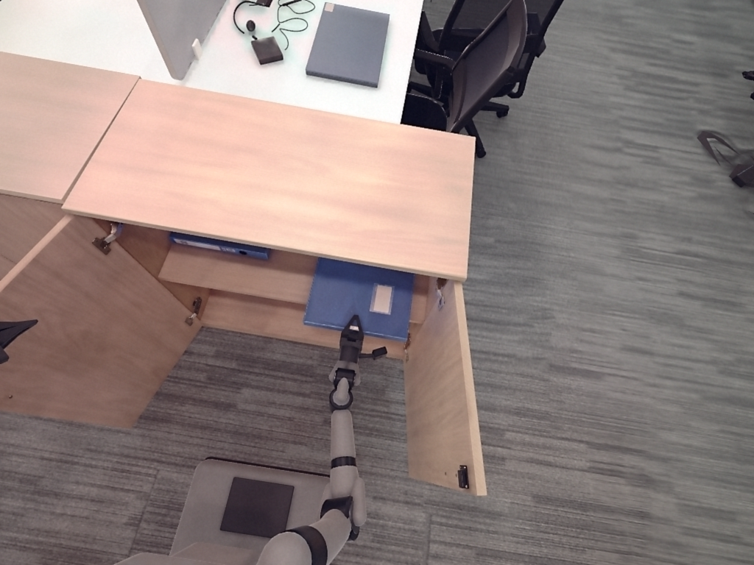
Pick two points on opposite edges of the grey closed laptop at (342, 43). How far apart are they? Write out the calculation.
True size: about 24.1 cm
Endpoints: (314, 38), (384, 51)
Apparent size = sqrt((384 - 314)^2 + (51 - 38)^2) = 71 px
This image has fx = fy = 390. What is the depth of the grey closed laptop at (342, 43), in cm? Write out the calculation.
Depth = focal length * true size / apparent size = 390 * 24.1 / 71 = 132.4 cm
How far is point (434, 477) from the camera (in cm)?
101.6
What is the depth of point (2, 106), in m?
0.940
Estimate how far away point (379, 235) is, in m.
0.874
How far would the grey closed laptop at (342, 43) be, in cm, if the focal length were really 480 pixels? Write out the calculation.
Depth = focal length * true size / apparent size = 480 * 24.1 / 71 = 162.9 cm
